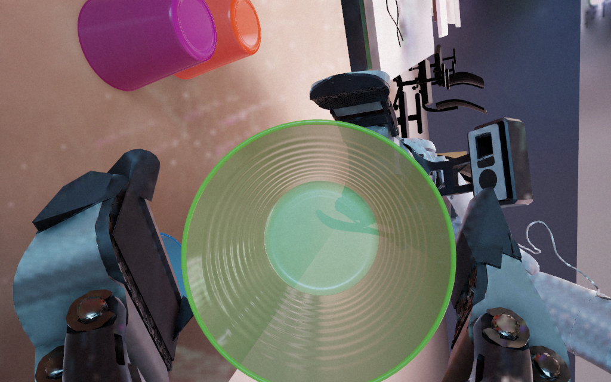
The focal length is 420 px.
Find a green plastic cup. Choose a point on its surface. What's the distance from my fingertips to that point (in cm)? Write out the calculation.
Where the fingertips would meet: pixel (314, 194), depth ~ 13.4 cm
Green plastic cup: pixel (338, 240), depth ~ 19.6 cm
Ahead = object depth - fingertip depth = 19.6 - 13.4 = 6.2 cm
Right of the fingertips ~ 1.2 cm
Down from the fingertips ~ 2.2 cm
Total distance = sqrt(ahead**2 + right**2 + down**2) = sqrt(6.2**2 + 1.2**2 + 2.2**2) = 6.7 cm
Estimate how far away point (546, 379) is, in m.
0.081
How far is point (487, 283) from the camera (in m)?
0.099
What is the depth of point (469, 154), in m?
0.347
